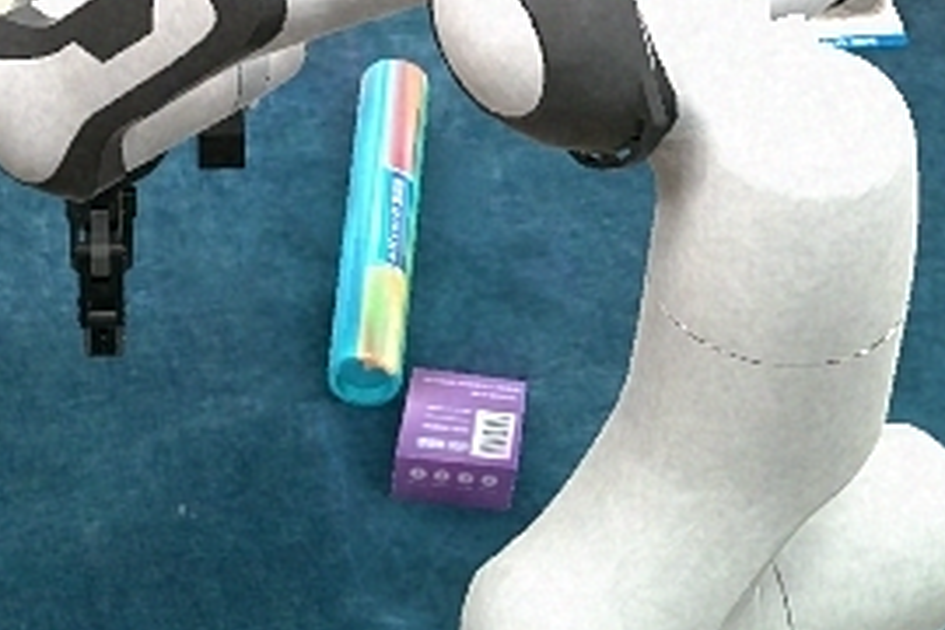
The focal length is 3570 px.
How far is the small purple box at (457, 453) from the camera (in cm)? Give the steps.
Real size ~ 7.9 cm
Endpoints: (451, 503), (467, 374)
Size in the image = sqrt((467 - 451)**2 + (503 - 374)**2) = 130 px
Distance = focal length * real size / size in the image = 3570 * 7.9 / 130 = 216.9 cm
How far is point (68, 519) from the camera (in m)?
2.068
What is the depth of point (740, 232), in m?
1.423
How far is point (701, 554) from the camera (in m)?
1.515
